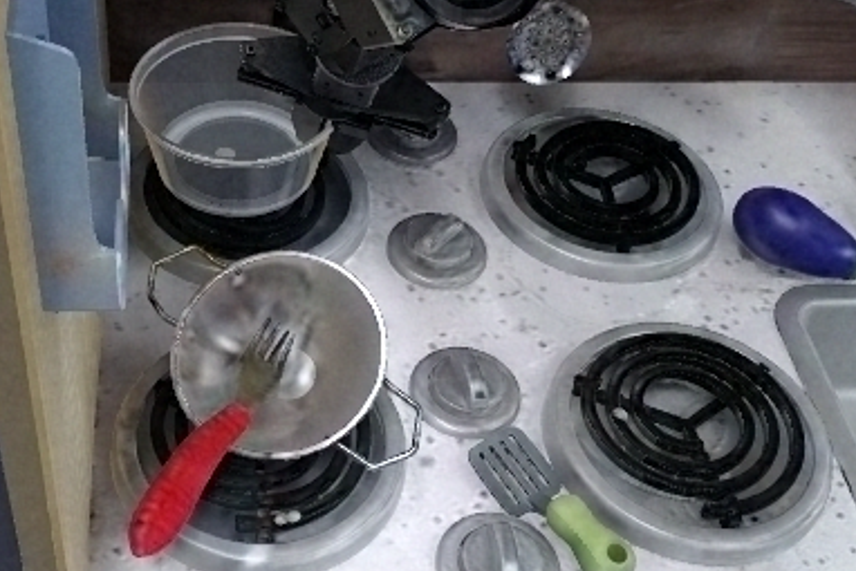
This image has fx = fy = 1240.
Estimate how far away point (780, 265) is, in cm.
65.9
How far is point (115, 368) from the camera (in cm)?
60.5
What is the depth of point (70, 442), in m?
0.449
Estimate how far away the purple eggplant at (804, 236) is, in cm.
64.7
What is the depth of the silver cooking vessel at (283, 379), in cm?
57.3
